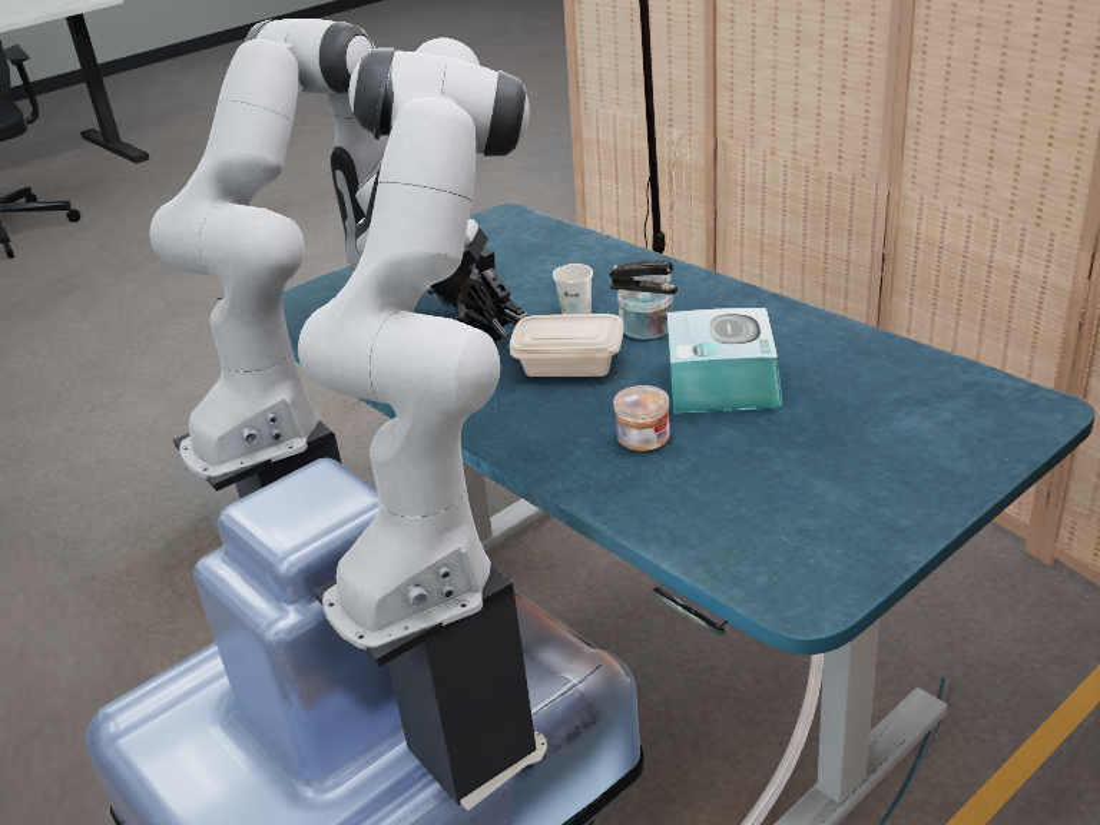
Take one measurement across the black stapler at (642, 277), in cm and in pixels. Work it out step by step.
True size ≈ 10.7 cm
Edge pixels: (611, 277), (669, 277)
Apparent size = 669 − 611 = 58 px
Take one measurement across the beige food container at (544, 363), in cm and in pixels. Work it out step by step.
True size ≈ 16.3 cm
Edge pixels: (524, 368), (617, 352)
Apparent size = √((617 − 524)² + (368 − 352)²) = 94 px
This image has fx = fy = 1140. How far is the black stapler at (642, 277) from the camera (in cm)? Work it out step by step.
Depth = focal length × true size / apparent size = 1140 × 10.7 / 58 = 210.3 cm
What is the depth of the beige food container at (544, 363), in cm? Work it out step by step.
Depth = focal length × true size / apparent size = 1140 × 16.3 / 94 = 197.7 cm
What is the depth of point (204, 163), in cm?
165.0
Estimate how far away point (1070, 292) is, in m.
2.185
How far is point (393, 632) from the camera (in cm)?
141.3
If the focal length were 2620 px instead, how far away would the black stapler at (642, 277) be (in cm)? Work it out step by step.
Depth = focal length × true size / apparent size = 2620 × 10.7 / 58 = 483.3 cm
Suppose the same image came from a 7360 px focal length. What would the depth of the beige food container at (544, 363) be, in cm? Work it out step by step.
Depth = focal length × true size / apparent size = 7360 × 16.3 / 94 = 1276.3 cm
